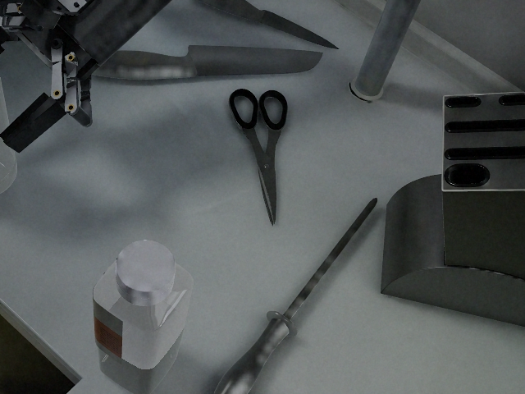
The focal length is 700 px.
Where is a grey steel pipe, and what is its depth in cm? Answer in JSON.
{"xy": [385, 36], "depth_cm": 77.6}
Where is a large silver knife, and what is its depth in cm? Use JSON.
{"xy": [197, 61], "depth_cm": 82.7}
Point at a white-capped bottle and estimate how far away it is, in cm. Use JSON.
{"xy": [157, 330], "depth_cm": 48.5}
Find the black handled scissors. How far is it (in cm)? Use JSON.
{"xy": [269, 163], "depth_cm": 76.3}
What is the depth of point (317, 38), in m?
0.89
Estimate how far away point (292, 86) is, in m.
0.84
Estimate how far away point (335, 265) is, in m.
0.71
